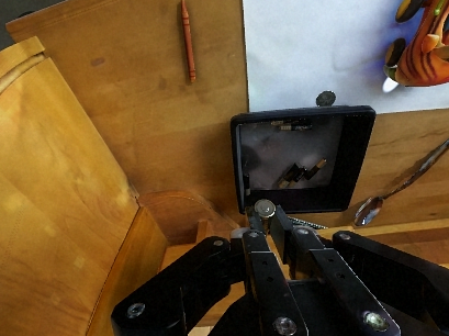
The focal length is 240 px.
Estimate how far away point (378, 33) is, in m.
0.271
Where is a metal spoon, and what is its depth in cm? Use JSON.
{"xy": [360, 219], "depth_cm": 43.9}
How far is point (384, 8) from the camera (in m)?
0.257
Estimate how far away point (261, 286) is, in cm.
8.0
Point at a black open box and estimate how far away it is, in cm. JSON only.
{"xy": [250, 134], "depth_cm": 35.5}
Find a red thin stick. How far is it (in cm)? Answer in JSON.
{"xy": [187, 28], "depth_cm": 27.5}
